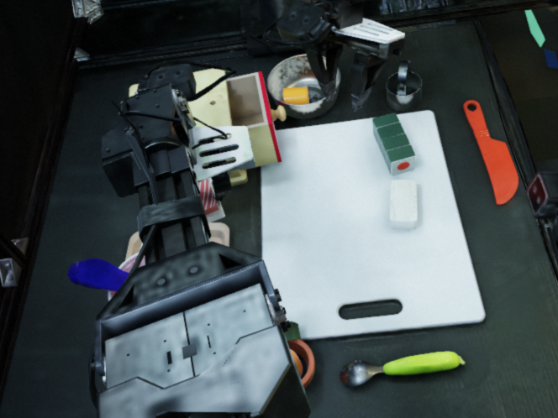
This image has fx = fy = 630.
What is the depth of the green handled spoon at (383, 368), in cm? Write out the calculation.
Actual size ≈ 14.2 cm
Edges: (339, 376), (457, 355)
Apparent size = √((457 − 339)² + (376 − 355)²) = 120 px
Depth = focal length × actual size / apparent size = 630 × 14.2 / 120 = 74.5 cm
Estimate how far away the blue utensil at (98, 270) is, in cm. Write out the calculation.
Actual size ≈ 3.4 cm
Edges: (93, 288), (102, 259)
Apparent size = √((102 − 93)² + (288 − 259)²) = 30 px
Depth = focal length × actual size / apparent size = 630 × 3.4 / 30 = 71.4 cm
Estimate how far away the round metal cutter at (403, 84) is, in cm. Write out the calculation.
Actual size ≈ 8.2 cm
Edges: (403, 60), (403, 110)
Apparent size = 110 − 60 = 50 px
Depth = focal length × actual size / apparent size = 630 × 8.2 / 50 = 103.3 cm
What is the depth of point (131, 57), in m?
1.161
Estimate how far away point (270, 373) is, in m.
0.292
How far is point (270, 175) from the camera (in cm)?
95.4
